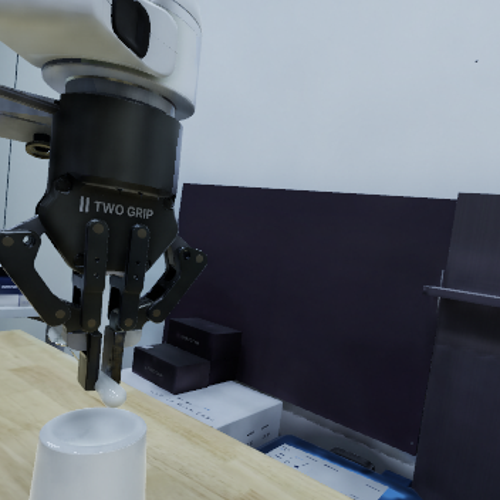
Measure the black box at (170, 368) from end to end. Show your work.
Real size ≈ 23.0 cm
Edge pixels: (133, 353), (208, 384)
Size in the image = √((208 - 133)² + (384 - 353)²) = 81 px
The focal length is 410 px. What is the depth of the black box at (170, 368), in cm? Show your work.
Distance = focal length × real size / size in the image = 410 × 23.0 / 81 = 116.4 cm
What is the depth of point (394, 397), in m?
0.959
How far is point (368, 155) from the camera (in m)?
1.024
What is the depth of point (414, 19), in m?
0.961
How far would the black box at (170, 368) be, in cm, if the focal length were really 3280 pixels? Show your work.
Distance = focal length × real size / size in the image = 3280 × 23.0 / 81 = 931.4 cm
